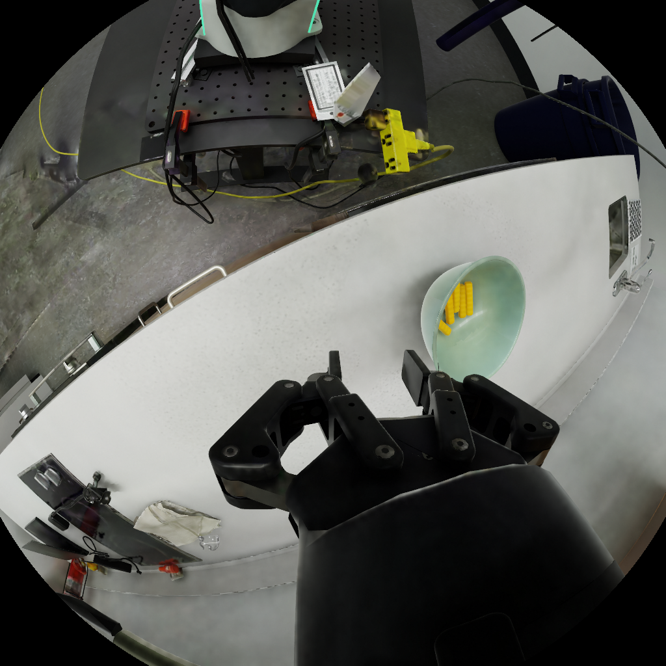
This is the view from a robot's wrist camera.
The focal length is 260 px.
Operator: What's the z-distance of the beige folded cloth at (x=172, y=528) from the camera (m)? A rough figure will do. Just the number.
Robot: 0.37
Operator: Estimate the distance from the camera to the point at (x=384, y=331). Use m. A rough figure will do. Just the number.
Robot: 0.34
Operator: Checking: how far is the point at (x=337, y=450) from my camera right now (m)? A rough figure will do. Just the number.
Robot: 0.08
